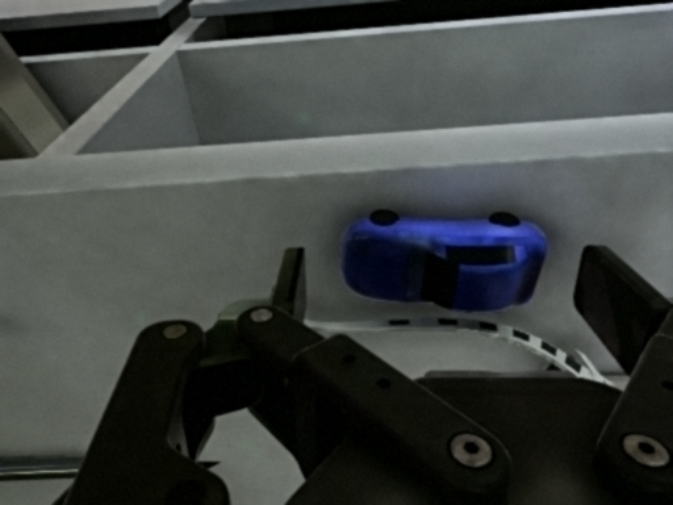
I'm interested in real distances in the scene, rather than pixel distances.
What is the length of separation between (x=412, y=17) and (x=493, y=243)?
0.486m

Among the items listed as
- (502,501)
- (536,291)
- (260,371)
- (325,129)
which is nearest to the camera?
(502,501)

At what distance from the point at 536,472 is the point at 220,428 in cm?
20.2

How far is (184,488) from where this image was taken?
75 millimetres

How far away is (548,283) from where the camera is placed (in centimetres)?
19.3

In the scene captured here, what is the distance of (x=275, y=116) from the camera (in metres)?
0.355

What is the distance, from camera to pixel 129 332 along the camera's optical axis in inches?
8.34

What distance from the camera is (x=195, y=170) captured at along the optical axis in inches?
6.90

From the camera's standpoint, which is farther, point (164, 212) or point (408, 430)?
point (164, 212)

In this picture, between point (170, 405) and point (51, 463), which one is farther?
point (51, 463)

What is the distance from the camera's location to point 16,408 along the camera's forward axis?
24.4 cm

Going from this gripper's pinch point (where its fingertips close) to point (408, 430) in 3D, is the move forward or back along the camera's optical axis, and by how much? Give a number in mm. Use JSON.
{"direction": "back", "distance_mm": 95}

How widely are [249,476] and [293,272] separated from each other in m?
0.186

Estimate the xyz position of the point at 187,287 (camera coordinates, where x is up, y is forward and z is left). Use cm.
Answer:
(-1.4, 19.7, 5.8)

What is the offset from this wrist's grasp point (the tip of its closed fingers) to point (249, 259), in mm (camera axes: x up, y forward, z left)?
(-2, 17, 65)

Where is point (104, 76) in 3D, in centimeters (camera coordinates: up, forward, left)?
(11.8, 34.0, 15.6)

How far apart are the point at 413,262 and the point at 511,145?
0.052m

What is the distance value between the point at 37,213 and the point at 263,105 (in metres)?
0.202

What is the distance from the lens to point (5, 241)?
185 mm

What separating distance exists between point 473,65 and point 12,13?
13.05 inches

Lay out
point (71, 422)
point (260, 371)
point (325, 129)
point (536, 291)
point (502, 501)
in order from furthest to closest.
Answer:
point (325, 129)
point (71, 422)
point (536, 291)
point (260, 371)
point (502, 501)

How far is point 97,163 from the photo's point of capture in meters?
0.186

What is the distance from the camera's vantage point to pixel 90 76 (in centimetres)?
34.0

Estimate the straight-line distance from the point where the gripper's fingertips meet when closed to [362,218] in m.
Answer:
0.027

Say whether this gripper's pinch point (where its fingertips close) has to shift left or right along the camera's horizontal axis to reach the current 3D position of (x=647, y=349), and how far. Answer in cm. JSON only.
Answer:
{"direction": "right", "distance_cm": 2.6}

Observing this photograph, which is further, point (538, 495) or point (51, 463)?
point (51, 463)

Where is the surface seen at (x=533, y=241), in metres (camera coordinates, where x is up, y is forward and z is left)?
(0.004, 0.163, -0.063)
